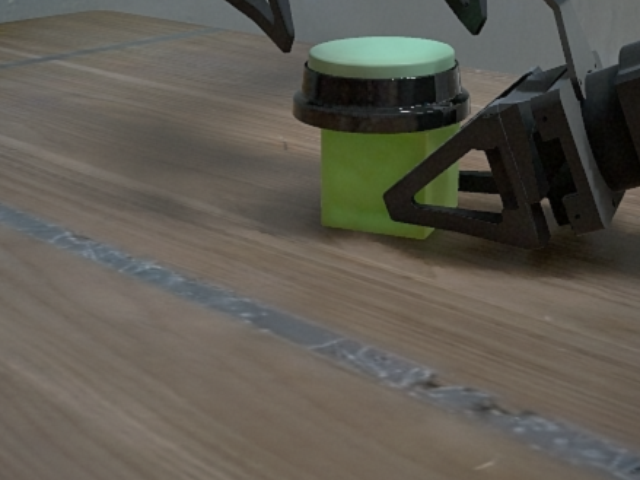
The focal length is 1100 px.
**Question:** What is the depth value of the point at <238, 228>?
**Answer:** Relative to the camera, the point at <238, 228> sits at a depth of 21.8 inches.

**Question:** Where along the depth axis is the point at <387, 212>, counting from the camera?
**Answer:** The estimated depth of the point at <387, 212> from the camera is 21.2 inches.

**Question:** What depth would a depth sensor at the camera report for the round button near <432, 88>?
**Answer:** Seen from the camera, the round button near <432, 88> lies at a depth of 20.4 inches.

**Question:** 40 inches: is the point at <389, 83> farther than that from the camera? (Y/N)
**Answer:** N

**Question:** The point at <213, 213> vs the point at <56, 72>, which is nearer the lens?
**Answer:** In the depth comparison of the point at <213, 213> and the point at <56, 72>, the closer one is the point at <213, 213>.

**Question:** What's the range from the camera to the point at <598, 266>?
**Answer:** The point at <598, 266> appears at a camera distance of 19.7 inches.

